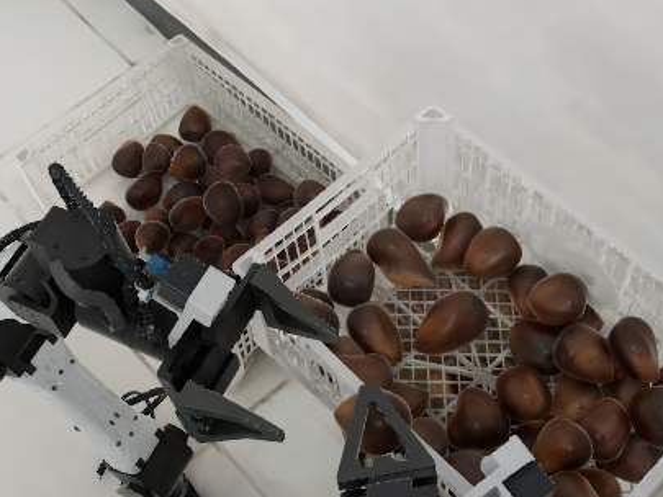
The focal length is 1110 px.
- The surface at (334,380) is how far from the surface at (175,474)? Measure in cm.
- 33.4 centimetres
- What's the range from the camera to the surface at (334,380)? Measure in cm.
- 104.1 centimetres
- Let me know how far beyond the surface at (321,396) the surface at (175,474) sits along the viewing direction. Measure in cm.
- 17.0 centimetres
